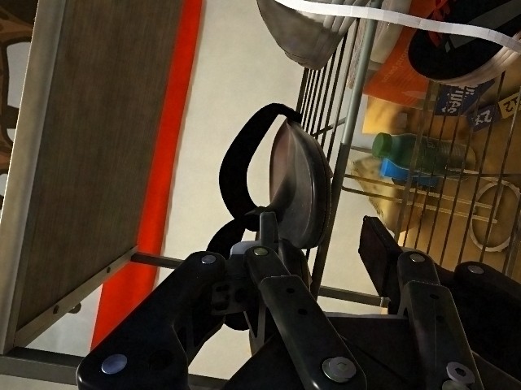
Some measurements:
- lateral correction for the spot at pixel (39, 159) (inches; count right as positive): -6.7
- the spot at pixel (417, 32) offset left or right of the jaws (inches; count right as positive): 7.0
- gripper advance to level with the black slide located at (297, 173) (inches): 4.2
- the spot at pixel (6, 227) offset left or right of the jaws (inches; count right as positive): -7.6
- TCP to the spot at pixel (39, 159) along tool axis (inches): 2.4
- Cam view up-or-down from the tool axis for the spot at pixel (39, 159): up
- Fingers up or down in cam image for the spot at pixel (417, 32): up
